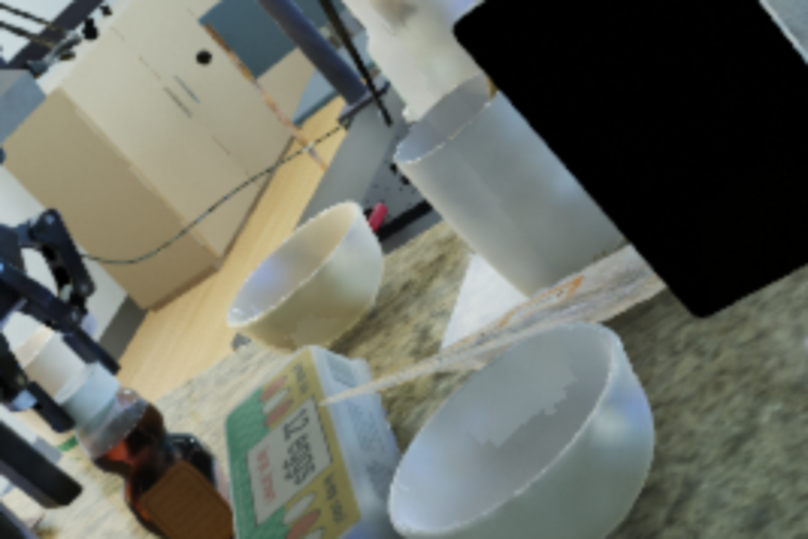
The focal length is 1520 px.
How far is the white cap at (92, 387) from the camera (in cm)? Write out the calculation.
Actual span ≈ 3.5 cm
Endpoints: (66, 414), (108, 372)
Apparent span = √((108 − 66)² + (414 − 372)²) = 59 px
Distance from the camera = focal length × actual span / apparent span = 1520 × 3.5 / 59 = 90.2 cm
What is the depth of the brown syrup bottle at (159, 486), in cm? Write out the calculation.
Actual span ≈ 6.1 cm
Endpoints: (133, 512), (204, 442)
Apparent span = √((204 − 133)² + (512 − 442)²) = 100 px
Distance from the camera = focal length × actual span / apparent span = 1520 × 6.1 / 100 = 92.7 cm
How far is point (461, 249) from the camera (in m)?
1.086
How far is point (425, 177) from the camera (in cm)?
87.9
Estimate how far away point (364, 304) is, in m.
1.095
